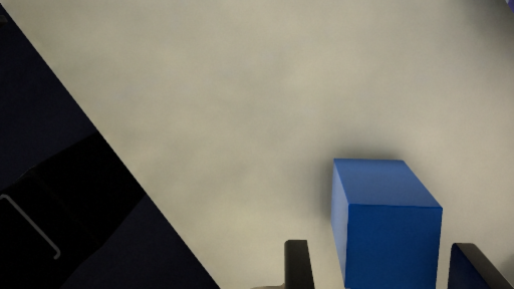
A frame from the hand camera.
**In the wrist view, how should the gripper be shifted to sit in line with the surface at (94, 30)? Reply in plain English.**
4.2 inches left and 2.8 inches up in the end effector's frame.

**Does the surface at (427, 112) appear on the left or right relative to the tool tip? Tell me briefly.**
Pretty sure it's right.

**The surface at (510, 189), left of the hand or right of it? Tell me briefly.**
My answer: right.

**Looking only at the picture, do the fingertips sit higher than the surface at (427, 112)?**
No.

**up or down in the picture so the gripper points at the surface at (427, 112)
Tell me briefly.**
Up, toward the surface at (427, 112).

